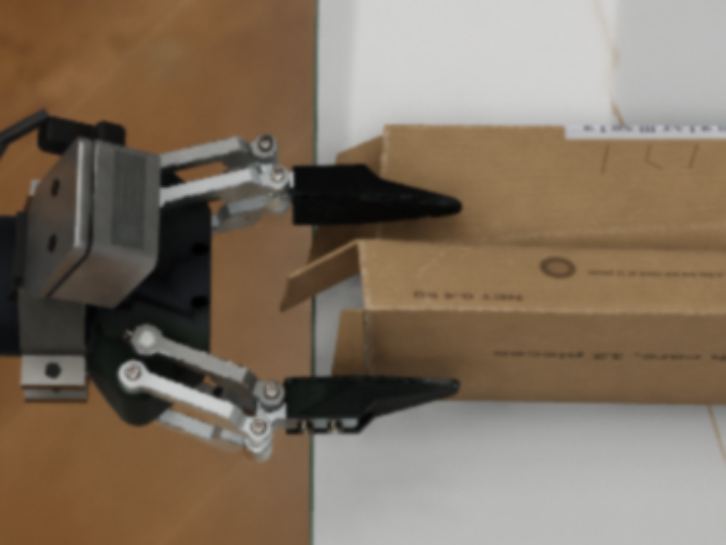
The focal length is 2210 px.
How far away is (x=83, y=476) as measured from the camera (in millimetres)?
1576

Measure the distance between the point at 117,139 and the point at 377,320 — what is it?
10.8 cm

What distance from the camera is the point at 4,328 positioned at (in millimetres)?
744

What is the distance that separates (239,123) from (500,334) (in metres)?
0.896

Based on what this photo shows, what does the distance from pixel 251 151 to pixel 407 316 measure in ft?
0.280

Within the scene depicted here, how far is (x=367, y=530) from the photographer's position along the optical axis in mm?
803

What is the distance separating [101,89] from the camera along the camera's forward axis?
164.0 cm

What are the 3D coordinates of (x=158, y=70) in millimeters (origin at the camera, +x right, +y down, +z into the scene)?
(-152, -150, 1642)

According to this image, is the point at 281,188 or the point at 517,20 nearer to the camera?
the point at 281,188

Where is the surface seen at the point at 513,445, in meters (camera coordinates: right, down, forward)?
(0.055, 0.063, 0.808)

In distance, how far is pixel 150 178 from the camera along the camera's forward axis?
2.322ft

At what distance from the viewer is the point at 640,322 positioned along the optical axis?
0.745m

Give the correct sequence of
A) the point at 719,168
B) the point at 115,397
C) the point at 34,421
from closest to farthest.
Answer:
1. the point at 115,397
2. the point at 719,168
3. the point at 34,421

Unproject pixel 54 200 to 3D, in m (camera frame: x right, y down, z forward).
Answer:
(-0.100, -0.023, 0.713)

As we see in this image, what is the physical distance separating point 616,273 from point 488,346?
0.167ft

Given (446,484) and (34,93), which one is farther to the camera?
(34,93)

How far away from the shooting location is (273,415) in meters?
0.746

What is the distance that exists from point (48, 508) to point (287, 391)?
0.861 meters

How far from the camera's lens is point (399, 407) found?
0.758 m

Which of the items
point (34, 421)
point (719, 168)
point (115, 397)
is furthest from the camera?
point (34, 421)

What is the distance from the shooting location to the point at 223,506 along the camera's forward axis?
5.143 feet

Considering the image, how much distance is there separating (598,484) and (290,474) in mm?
782
